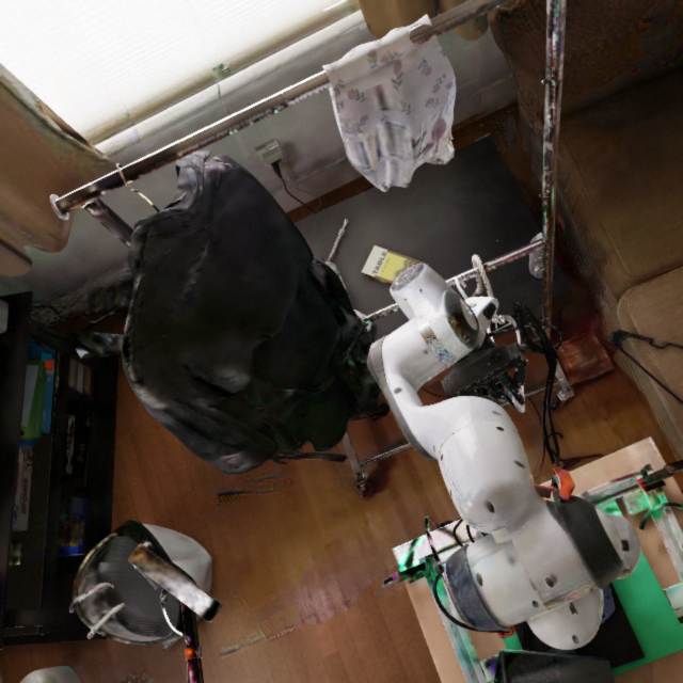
**Estimate, in the real 3D scene, the distance from the reddish-brown square package at column 582, row 364 to the metal rack at column 554, row 49.
A. 1.47 m
B. 0.84 m**
A

**Okay, the reddish-brown square package at column 582, row 364 versus the dark clothes hanger at column 615, row 339: which one's closer to the camera?
A. the dark clothes hanger
B. the reddish-brown square package**
A

**In this picture, how far from the camera is the metal rack at column 554, row 49?
A. 1.05 m
B. 0.68 m**
A

**Depth reading at the dark hanging coat at column 258, row 365?
A. 0.84 m
B. 0.32 m
C. 1.36 m
D. 0.52 m**
C

**Identify whichever of the point at column 213, row 306 and the white cloth at column 378, row 104 lies farther from the camera.
A. the white cloth at column 378, row 104
B. the point at column 213, row 306**
B

**distance camera the point at column 65, row 676
A. 4.58 m
B. 2.40 m**
B

